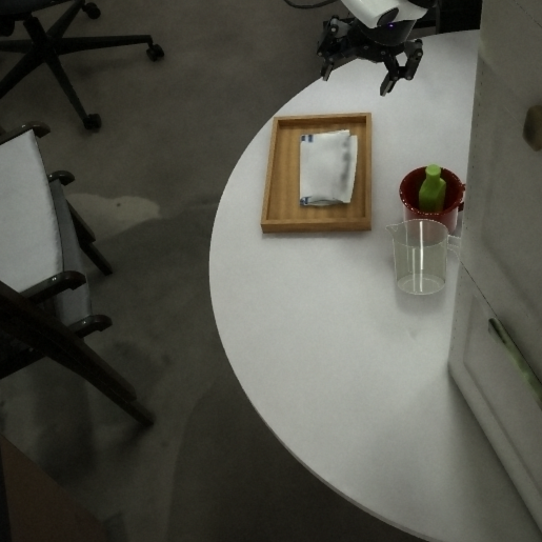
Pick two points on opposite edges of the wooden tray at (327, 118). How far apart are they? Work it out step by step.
Actual size ≈ 15.3 cm
Edges: (277, 121), (366, 117)
Size in pixels = √((366 - 277)² + (121 - 117)²) = 89 px
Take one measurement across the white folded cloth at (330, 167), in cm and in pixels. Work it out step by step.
Actual size ≈ 9.3 cm
Edges: (299, 167), (355, 167)
Size in pixels = 355 - 299 = 56 px
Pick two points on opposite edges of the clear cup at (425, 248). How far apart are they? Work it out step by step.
Actual size ≈ 10.5 cm
Edges: (420, 219), (434, 292)
Size in pixels = √((434 - 420)² + (292 - 219)²) = 74 px
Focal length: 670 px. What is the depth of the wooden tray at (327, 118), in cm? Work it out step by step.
Depth = focal length × actual size / size in pixels = 670 × 15.3 / 89 = 115.2 cm
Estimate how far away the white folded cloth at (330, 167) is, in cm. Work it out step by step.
Depth = focal length × actual size / size in pixels = 670 × 9.3 / 56 = 111.3 cm
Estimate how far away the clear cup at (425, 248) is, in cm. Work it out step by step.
Depth = focal length × actual size / size in pixels = 670 × 10.5 / 74 = 95.1 cm
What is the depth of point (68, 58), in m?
2.584
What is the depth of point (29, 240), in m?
1.351
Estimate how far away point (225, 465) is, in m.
1.599
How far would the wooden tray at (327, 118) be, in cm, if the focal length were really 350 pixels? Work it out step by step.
Depth = focal length × actual size / size in pixels = 350 × 15.3 / 89 = 60.2 cm
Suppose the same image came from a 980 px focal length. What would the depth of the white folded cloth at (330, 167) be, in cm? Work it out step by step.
Depth = focal length × actual size / size in pixels = 980 × 9.3 / 56 = 162.8 cm
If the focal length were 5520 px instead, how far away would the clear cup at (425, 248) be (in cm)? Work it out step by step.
Depth = focal length × actual size / size in pixels = 5520 × 10.5 / 74 = 783.2 cm
